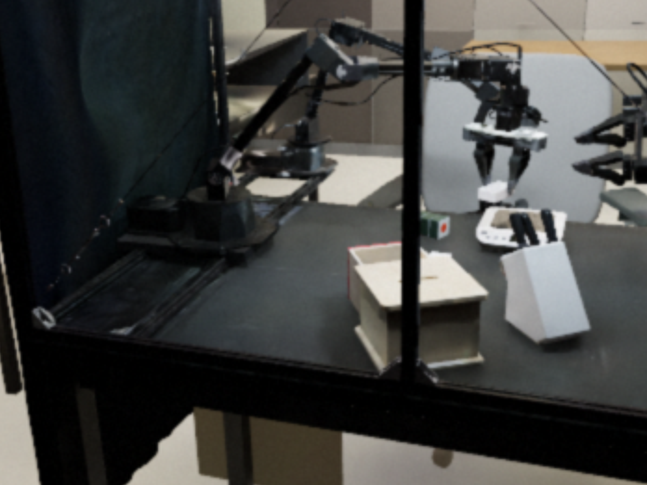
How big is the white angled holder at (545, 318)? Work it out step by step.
Actual size: about 14.3 cm
Opposite edges: (524, 247), (554, 341)
Apparent size = sqrt((554 - 524)^2 + (341 - 247)^2) = 99 px
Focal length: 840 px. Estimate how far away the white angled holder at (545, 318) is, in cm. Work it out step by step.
Distance = focal length * actual size / apparent size = 840 * 14.3 / 99 = 121.3 cm
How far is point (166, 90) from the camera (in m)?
1.730
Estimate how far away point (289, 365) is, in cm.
116.9
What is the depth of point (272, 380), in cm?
117.9
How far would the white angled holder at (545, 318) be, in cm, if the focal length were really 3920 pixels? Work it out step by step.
Distance = focal length * actual size / apparent size = 3920 * 14.3 / 99 = 566.2 cm
